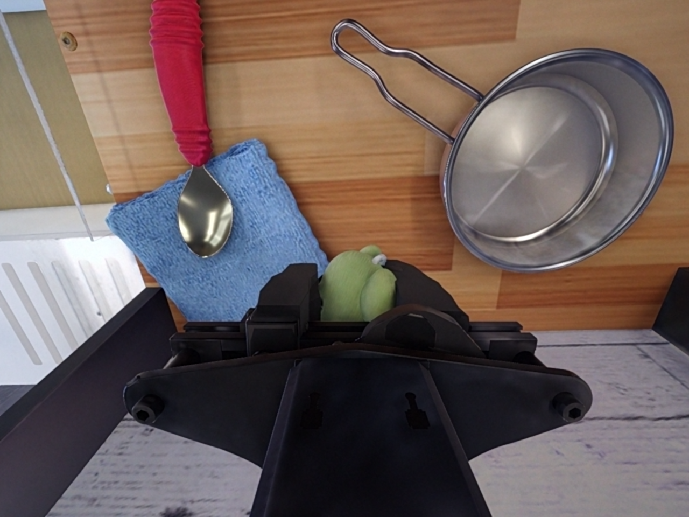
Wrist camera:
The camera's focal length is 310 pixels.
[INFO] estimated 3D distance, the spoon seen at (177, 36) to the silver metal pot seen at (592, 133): 0.203 meters
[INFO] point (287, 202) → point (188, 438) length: 0.122 meters
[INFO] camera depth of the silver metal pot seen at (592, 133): 0.157 meters
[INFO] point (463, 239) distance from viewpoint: 0.151 meters
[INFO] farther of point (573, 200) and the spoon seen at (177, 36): point (573, 200)
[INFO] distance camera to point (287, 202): 0.168 meters
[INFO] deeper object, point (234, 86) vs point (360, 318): point (234, 86)
